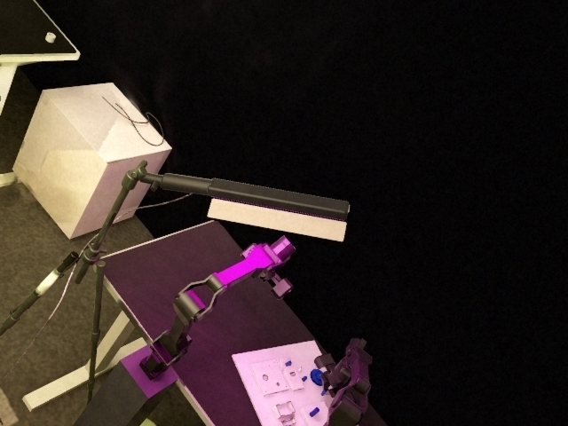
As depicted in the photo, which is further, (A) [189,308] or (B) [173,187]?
(B) [173,187]

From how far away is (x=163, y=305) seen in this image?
1.92 meters

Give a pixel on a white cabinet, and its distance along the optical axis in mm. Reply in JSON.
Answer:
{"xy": [71, 126], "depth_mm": 2708}

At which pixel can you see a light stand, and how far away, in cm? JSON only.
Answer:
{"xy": [233, 191], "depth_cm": 152.2}

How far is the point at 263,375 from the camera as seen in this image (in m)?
1.93

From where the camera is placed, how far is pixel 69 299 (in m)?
2.76

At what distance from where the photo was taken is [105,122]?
9.295ft

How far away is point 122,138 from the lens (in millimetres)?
2824

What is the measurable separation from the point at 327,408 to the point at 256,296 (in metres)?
0.47

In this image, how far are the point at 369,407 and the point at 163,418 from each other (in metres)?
1.00

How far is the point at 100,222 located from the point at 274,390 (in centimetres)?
155.5

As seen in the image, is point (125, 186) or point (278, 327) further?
point (278, 327)

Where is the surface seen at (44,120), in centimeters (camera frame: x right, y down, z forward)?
(-113.9, -44.2, 279.9)

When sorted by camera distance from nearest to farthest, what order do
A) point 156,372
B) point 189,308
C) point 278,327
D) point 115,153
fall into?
point 189,308 → point 156,372 → point 278,327 → point 115,153

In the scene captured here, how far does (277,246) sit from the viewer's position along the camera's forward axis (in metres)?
1.68

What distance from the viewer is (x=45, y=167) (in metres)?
2.89

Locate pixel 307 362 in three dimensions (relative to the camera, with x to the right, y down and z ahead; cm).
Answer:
(8.4, 53.2, 209.3)

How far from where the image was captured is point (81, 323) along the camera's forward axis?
2706 mm

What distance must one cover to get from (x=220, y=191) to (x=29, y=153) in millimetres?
1801
